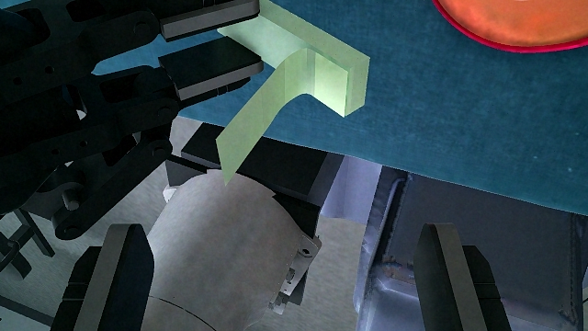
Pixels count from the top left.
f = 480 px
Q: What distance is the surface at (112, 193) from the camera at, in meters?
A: 0.190 m
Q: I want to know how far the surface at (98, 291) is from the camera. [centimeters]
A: 10.6 cm
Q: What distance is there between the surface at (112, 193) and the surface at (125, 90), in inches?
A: 1.6 in
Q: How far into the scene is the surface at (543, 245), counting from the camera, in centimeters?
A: 48.8 cm
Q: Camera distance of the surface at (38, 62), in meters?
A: 0.137 m
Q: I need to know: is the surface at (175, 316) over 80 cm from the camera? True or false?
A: false
